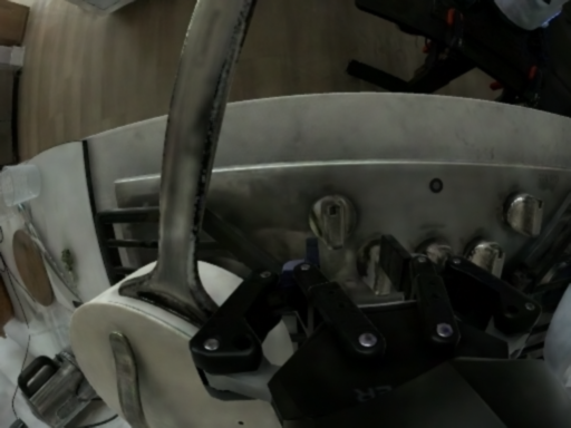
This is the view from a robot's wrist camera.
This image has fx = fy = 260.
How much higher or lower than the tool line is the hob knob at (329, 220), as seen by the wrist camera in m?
up: 0.003

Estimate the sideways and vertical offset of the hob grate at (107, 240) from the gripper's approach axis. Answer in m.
left: 0.258 and down: 0.038

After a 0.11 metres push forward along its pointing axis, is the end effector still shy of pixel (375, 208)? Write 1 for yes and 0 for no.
0

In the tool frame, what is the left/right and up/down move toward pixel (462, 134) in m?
right: 0.140 and up: 0.084

